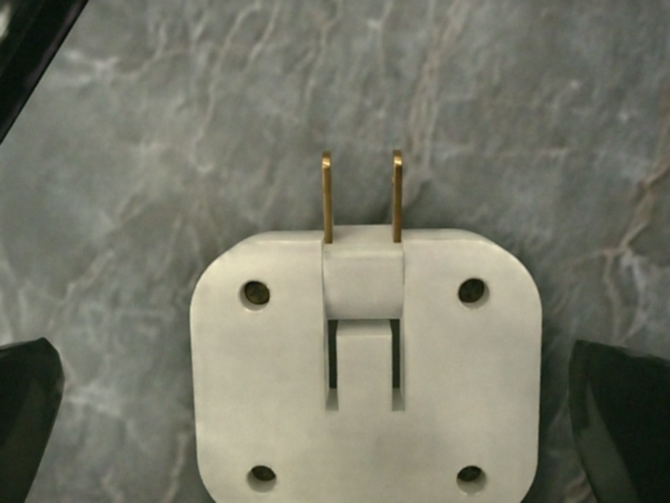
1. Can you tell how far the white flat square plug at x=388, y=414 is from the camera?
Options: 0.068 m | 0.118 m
0.118 m
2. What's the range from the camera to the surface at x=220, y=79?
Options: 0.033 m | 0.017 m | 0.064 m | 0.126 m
0.126 m
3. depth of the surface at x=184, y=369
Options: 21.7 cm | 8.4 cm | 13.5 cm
13.5 cm
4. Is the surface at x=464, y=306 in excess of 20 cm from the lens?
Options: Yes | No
No
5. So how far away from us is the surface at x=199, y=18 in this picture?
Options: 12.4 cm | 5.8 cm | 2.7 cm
12.4 cm
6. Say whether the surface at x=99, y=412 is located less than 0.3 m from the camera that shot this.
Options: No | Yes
Yes
